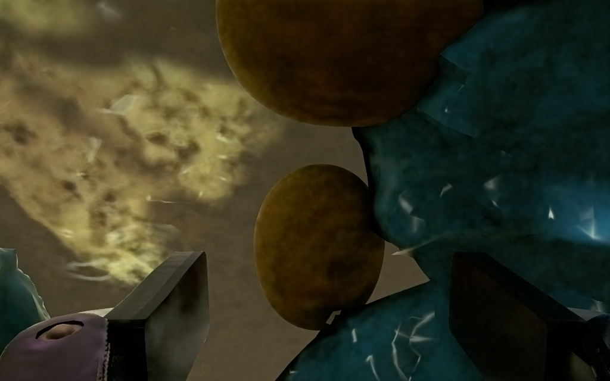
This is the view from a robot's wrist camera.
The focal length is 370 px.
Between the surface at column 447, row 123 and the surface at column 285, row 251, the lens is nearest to the surface at column 447, row 123.
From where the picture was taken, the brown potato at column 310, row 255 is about 4in away.
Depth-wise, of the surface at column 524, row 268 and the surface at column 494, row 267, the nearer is the surface at column 494, row 267.
